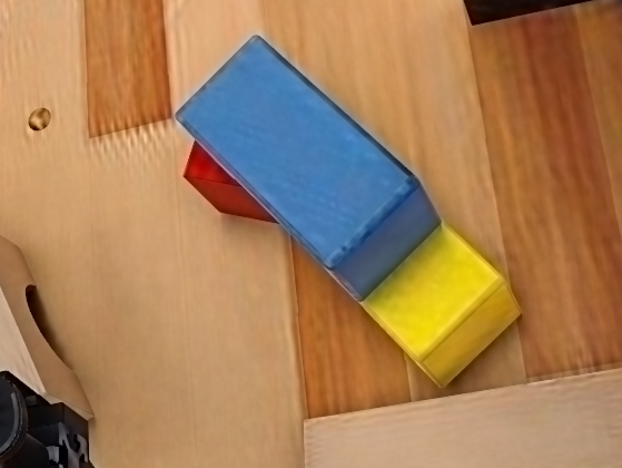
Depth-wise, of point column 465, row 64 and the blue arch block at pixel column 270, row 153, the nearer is the blue arch block at pixel column 270, row 153.
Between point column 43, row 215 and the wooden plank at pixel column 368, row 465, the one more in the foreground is the wooden plank at pixel column 368, row 465.
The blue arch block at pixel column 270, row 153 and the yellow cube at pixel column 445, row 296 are 55 mm apart.
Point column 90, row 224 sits 386 mm from the camera.
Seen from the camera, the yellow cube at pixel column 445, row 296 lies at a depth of 314 mm.
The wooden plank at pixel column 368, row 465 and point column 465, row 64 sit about 117 mm from each other.
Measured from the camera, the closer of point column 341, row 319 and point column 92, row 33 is point column 341, row 319.
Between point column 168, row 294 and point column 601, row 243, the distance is 122 mm.
